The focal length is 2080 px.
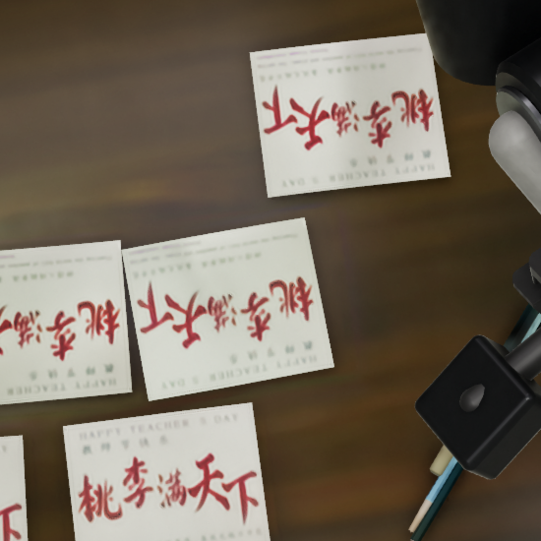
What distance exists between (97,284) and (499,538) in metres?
0.270

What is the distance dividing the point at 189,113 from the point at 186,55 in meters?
0.036

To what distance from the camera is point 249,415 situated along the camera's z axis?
46.40 inches

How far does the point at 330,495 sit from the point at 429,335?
108 millimetres

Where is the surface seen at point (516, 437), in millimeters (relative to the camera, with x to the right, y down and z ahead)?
(98, 66, 823)

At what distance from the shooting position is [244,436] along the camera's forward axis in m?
1.175

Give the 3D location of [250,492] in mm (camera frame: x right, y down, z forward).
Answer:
(-11, 125, 1167)

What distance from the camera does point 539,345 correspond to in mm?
825

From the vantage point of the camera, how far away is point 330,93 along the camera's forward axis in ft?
4.019

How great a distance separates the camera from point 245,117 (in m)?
1.223

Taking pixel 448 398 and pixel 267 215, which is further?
pixel 267 215

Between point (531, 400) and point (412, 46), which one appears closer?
point (531, 400)

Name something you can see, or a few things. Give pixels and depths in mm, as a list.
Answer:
- long dark green pencil (419, 529): 1160 mm
- white greeting card (385, 118): 1222 mm

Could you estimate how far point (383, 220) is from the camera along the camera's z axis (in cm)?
120.9

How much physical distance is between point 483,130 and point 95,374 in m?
0.269

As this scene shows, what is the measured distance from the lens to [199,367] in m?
1.185

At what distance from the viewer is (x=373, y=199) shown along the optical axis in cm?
121.2
